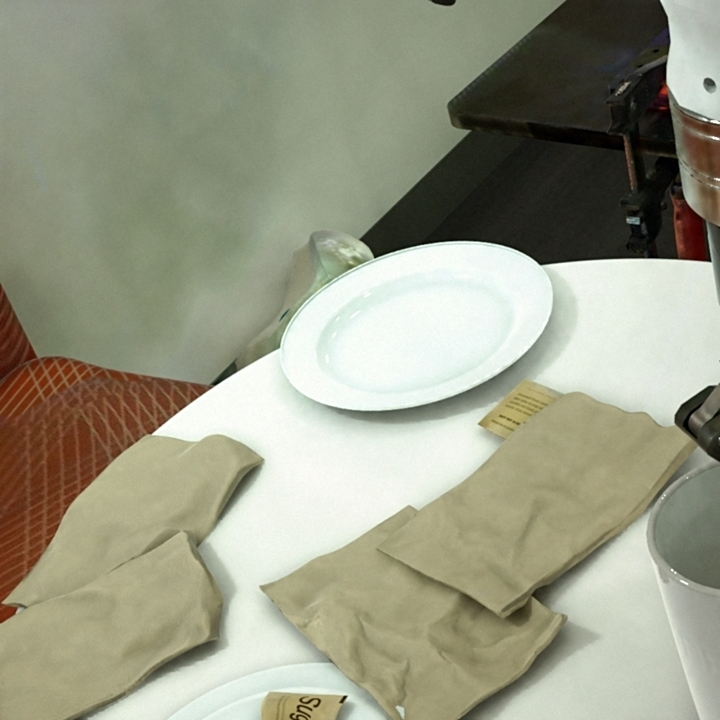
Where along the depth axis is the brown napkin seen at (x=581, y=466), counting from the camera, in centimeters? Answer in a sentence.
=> I'd say 93.0cm.
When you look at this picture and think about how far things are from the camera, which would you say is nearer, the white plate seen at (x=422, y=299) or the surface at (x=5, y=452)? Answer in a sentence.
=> The nearer one is the white plate seen at (x=422, y=299).
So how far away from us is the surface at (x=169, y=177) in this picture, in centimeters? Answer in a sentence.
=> Its depth is about 215.9cm.
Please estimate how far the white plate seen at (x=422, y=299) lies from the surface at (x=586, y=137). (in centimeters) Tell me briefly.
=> approx 22.1cm
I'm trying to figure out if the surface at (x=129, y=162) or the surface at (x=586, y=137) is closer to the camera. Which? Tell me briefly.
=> the surface at (x=586, y=137)
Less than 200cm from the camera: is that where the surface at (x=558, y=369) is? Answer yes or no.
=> Yes
